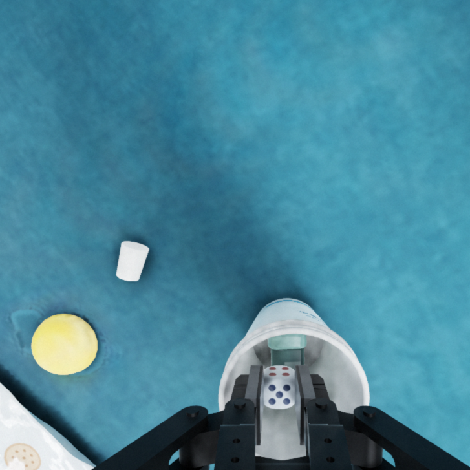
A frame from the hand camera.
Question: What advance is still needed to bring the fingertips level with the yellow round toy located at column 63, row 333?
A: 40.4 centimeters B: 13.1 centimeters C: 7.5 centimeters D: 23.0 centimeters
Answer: C

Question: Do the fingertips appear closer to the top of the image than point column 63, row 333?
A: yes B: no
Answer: B

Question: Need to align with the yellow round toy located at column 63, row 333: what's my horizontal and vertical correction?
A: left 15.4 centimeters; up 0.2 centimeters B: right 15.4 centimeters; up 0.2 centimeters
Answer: A

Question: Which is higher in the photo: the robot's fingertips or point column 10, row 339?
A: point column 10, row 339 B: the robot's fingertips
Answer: A

